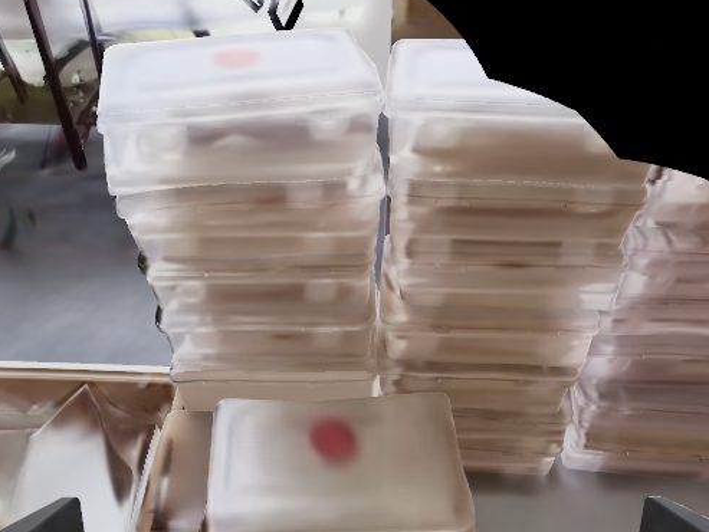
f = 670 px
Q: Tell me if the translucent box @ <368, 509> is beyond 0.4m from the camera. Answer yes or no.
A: No.
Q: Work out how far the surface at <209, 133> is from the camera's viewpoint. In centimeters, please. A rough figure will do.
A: 24
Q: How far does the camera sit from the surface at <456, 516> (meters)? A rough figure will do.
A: 0.26
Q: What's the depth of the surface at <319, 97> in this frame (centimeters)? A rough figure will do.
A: 24
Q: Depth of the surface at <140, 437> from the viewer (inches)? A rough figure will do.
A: 14
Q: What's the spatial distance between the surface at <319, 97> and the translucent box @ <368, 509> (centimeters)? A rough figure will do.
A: 16
